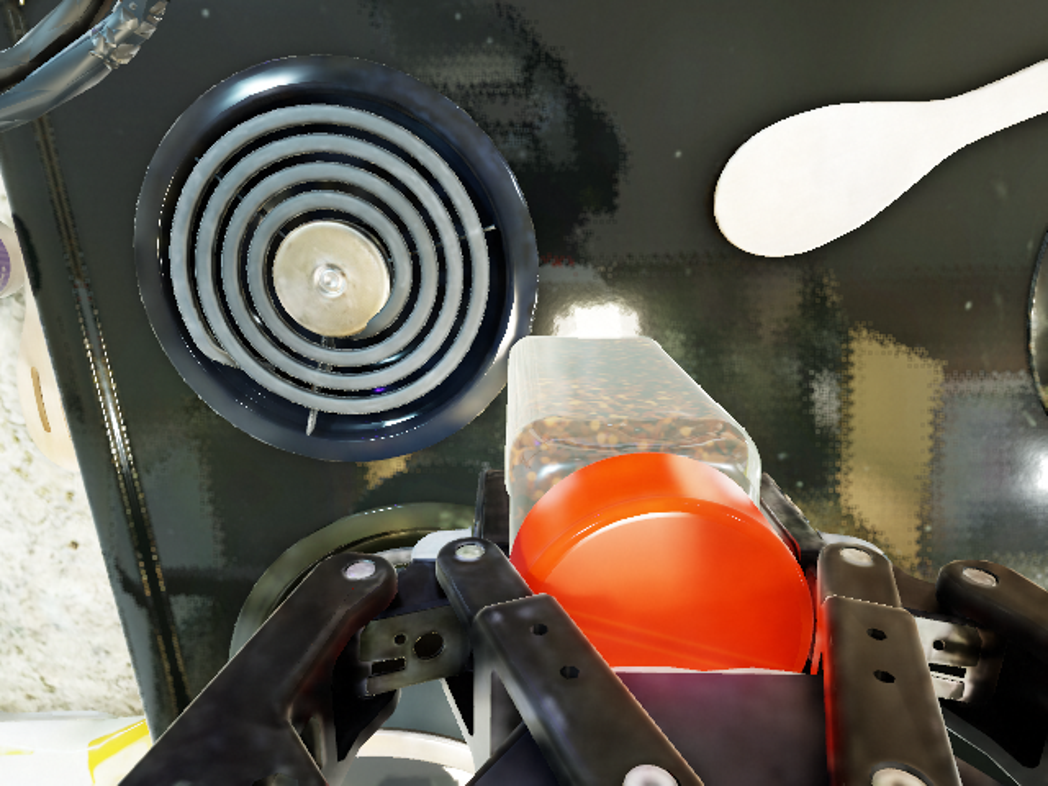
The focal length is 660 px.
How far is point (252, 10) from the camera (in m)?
0.28
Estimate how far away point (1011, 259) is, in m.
0.31
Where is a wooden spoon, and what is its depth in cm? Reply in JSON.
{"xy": [811, 179], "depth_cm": 29.4}
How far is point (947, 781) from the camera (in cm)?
6.7
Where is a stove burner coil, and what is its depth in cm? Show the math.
Pixel: (361, 300)
Edges: (198, 157), (459, 361)
Span in pixels = √((459 − 198)² + (361 − 157)²) = 331 px
Actual span ≈ 14.4 cm
Depth = focal length × actual span ÷ span in pixels = 660 × 14.4 ÷ 331 = 28.7 cm
